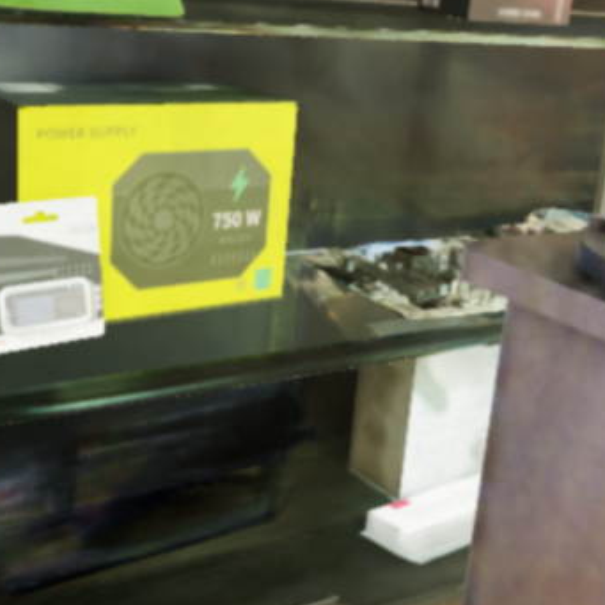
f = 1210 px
Prompt: the camera and the yellow power supply box seen at 180,174 more than 0.6 m apart?
Response: Yes.

Prompt: Checking: how far is the white flash drive package seen at 64,286 from my camera right now?
Response: Around 0.940 m.

Prompt: How far is it from the white flash drive package seen at 64,286 over to the long white box seen at 419,522?
Response: Around 0.465 m.

Prompt: What's the camera's distance to the point at 439,249?
Response: Around 1.281 m.

Prompt: Could you tell me how far apart the yellow power supply box seen at 180,174 and the point at 130,146 really are?
Response: Around 0.053 m.

Prompt: Which is the closer of the two, the long white box seen at 419,522 or the point at 130,146?
Response: The point at 130,146.

